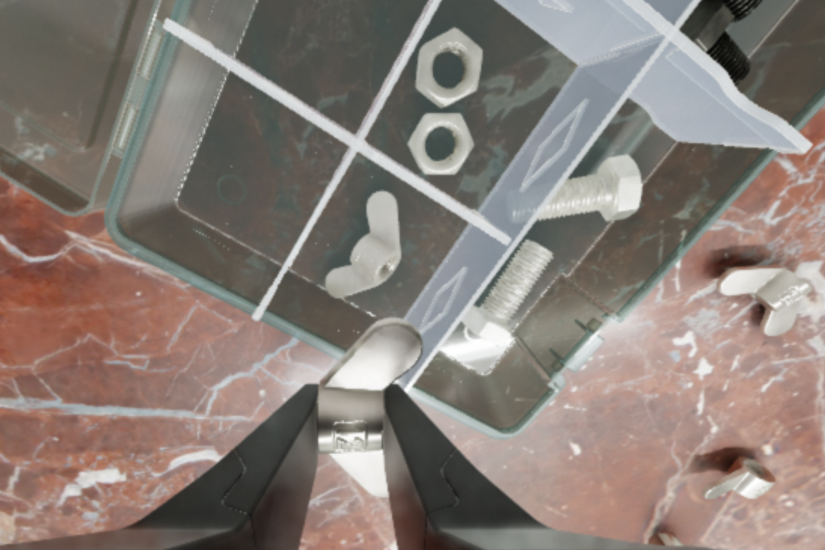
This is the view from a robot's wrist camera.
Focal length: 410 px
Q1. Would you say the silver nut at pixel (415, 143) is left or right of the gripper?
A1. right

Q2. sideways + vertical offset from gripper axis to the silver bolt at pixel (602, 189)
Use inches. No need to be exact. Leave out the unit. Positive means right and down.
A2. 4, -2

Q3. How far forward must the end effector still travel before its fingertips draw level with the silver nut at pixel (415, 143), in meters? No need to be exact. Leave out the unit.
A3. 0.09

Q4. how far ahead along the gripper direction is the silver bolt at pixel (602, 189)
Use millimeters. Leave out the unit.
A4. 81

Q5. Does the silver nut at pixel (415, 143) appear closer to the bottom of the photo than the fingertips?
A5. no

